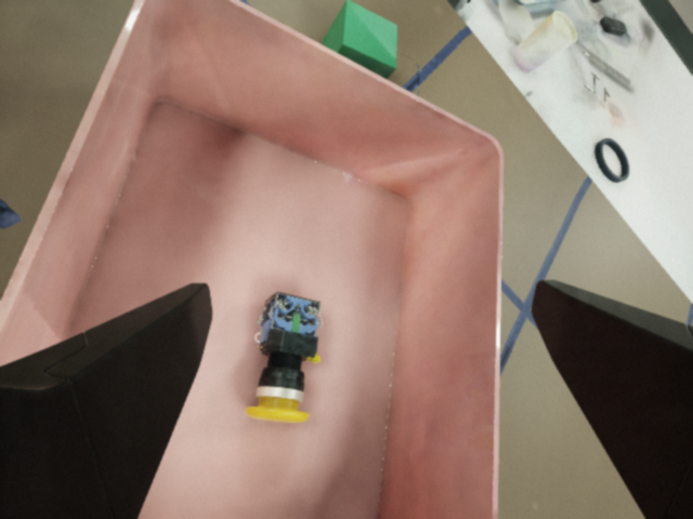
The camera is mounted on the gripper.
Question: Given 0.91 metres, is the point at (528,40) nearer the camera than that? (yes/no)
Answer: yes

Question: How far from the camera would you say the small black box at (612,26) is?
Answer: about 0.847 metres

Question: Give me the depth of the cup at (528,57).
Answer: about 0.655 metres

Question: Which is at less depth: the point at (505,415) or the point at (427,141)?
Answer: the point at (427,141)

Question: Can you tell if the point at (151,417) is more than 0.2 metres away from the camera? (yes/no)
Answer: no

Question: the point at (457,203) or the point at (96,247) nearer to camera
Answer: the point at (96,247)

